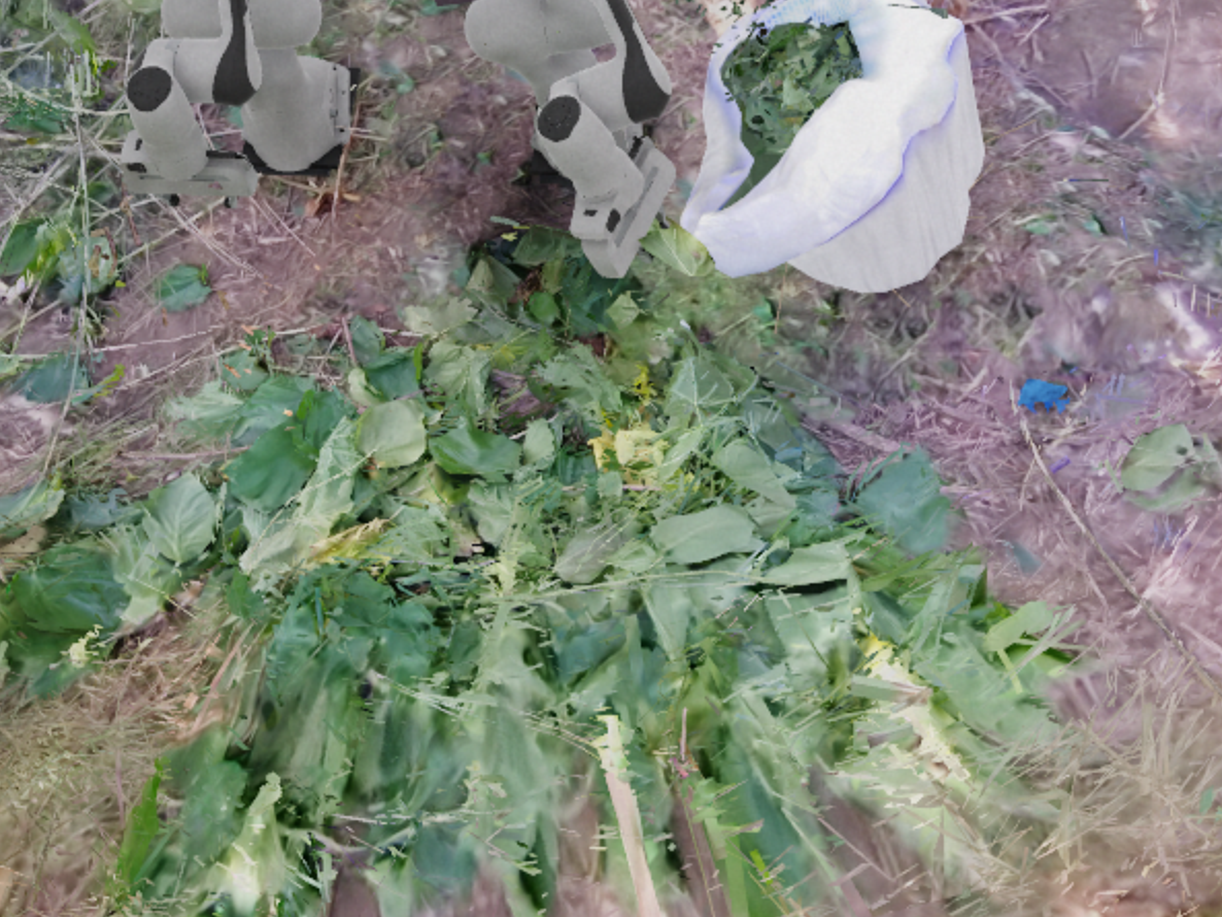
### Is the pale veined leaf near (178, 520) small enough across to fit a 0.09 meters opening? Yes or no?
no

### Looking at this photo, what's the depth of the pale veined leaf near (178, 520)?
approximately 4.69 meters

